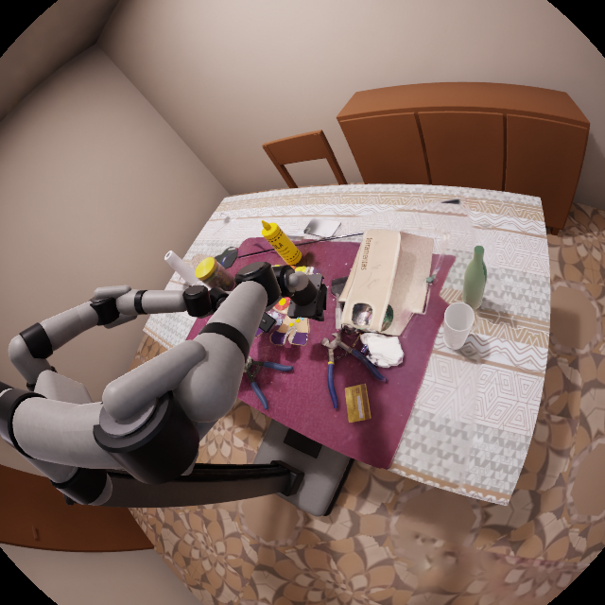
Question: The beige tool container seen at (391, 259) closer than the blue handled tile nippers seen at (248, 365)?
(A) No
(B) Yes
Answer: B

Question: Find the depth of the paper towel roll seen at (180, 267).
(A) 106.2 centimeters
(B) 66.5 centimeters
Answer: A

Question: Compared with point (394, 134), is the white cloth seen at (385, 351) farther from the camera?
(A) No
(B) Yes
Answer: A

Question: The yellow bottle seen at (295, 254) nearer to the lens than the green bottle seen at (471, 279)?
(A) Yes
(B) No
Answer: B

